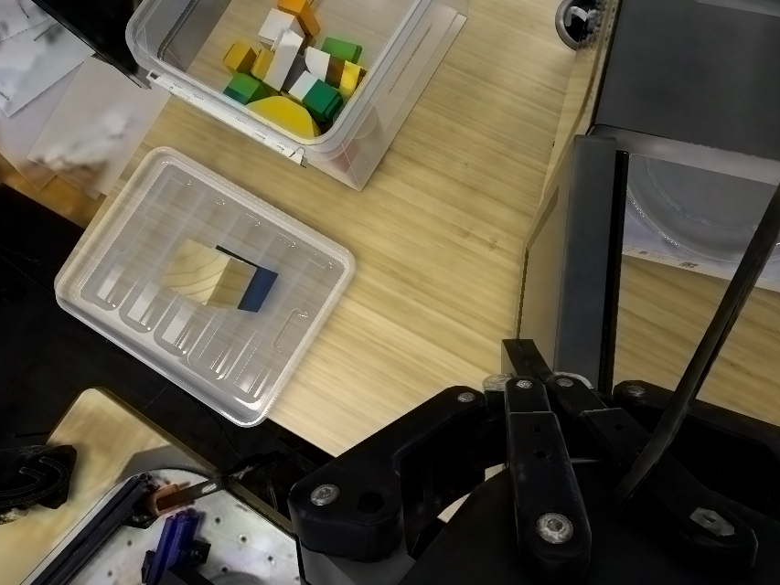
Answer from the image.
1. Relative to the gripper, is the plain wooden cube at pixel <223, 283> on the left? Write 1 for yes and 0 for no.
1
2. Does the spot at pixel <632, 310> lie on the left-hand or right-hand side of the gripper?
right
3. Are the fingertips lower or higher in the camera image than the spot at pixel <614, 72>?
lower
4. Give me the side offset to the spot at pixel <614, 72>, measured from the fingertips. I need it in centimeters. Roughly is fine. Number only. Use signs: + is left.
-7
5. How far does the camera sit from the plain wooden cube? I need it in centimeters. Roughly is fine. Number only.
40
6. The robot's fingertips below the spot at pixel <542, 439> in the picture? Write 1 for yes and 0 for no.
0
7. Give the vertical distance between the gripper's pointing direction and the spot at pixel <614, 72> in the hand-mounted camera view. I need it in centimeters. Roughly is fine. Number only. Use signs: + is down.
-13
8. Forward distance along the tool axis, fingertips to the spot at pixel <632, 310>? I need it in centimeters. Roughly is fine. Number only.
29
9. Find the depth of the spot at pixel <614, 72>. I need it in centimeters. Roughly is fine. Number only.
24
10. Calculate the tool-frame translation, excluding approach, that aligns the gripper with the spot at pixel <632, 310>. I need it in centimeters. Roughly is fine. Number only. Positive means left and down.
(-19, 7)
